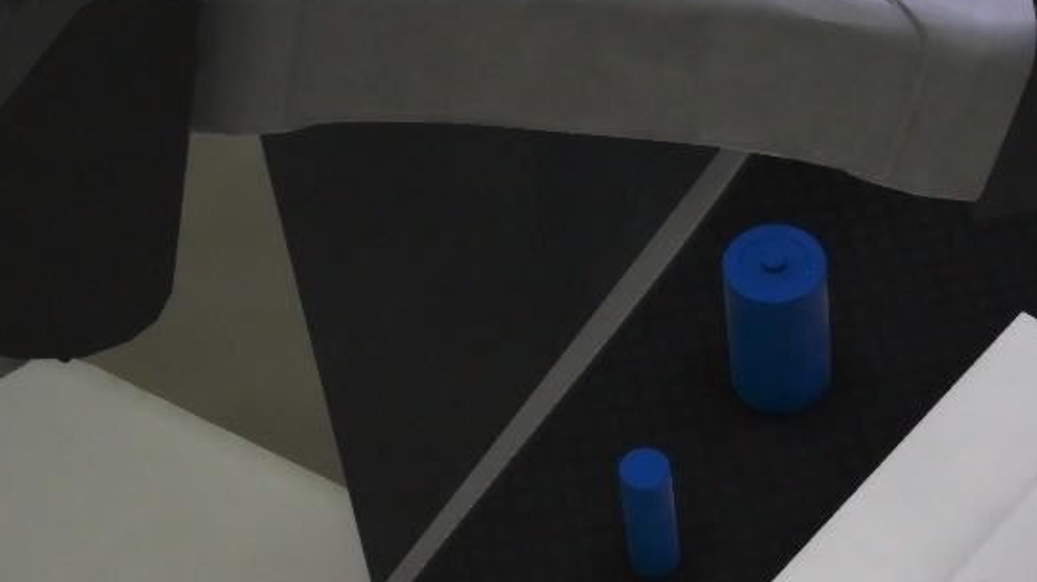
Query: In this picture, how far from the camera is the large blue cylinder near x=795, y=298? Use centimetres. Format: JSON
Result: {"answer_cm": 97.8}
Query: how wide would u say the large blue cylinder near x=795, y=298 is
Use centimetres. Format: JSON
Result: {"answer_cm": 3.3}
